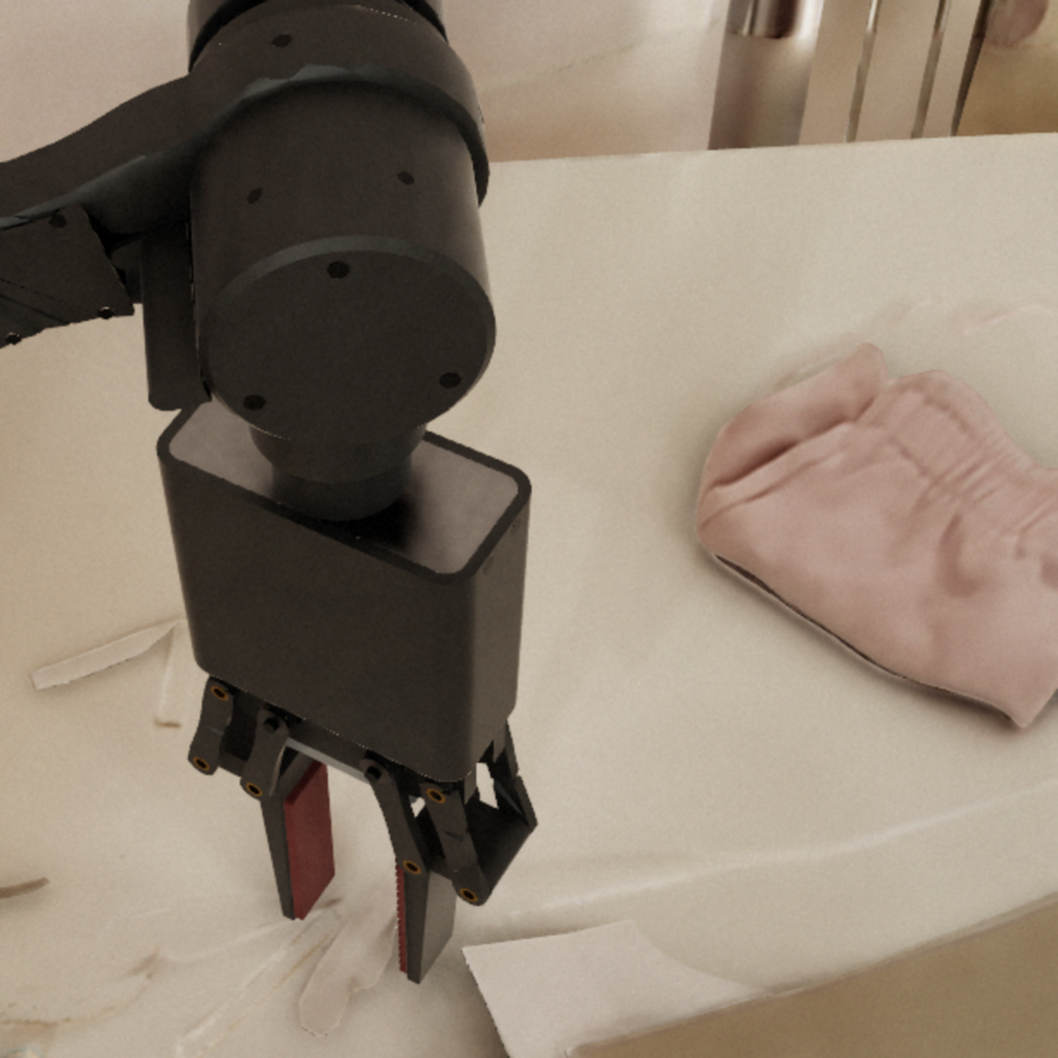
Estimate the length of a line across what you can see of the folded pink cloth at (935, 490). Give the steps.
Physical size ≈ 10.4 cm
Endpoints: (835, 638), (990, 409)
Apparent size = √((990 - 835)² + (638 - 409)²) = 277 px
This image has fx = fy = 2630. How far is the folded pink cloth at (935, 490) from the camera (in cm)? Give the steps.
Depth = focal length × physical size / apparent size = 2630 × 10.4 / 277 = 98.7 cm
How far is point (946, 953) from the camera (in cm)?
85.9
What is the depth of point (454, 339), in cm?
52.2
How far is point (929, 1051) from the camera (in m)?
0.838
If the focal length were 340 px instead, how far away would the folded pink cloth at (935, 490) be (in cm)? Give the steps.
Depth = focal length × physical size / apparent size = 340 × 10.4 / 277 = 12.8 cm
